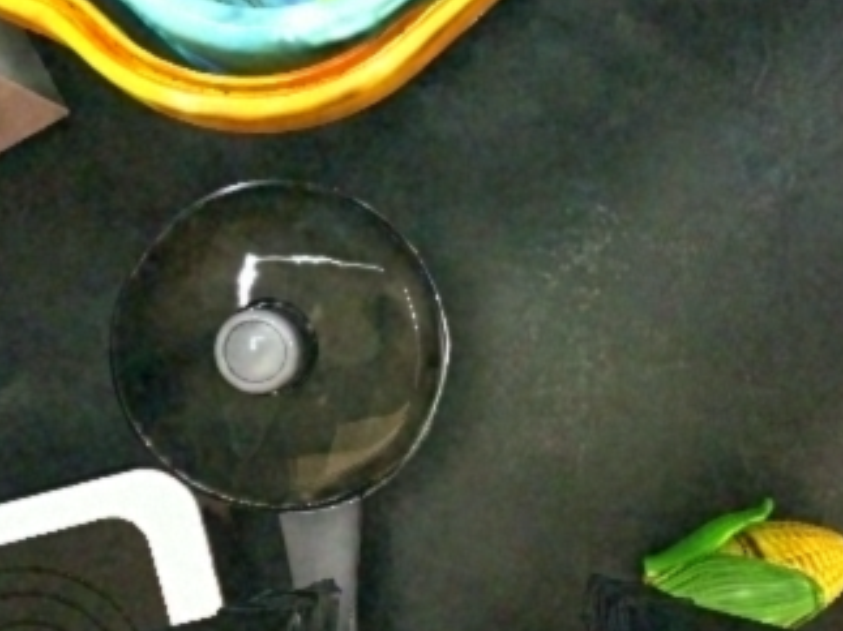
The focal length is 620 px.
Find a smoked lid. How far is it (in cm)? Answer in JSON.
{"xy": [285, 361], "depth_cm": 19.5}
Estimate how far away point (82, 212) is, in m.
0.257
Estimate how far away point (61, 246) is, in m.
0.257
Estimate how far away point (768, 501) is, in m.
0.242
